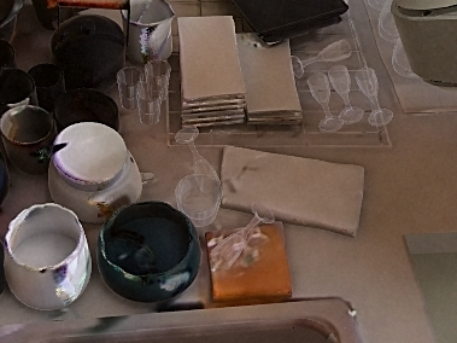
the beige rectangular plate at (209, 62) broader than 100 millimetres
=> No.
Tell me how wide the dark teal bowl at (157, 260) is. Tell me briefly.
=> 113 millimetres wide.
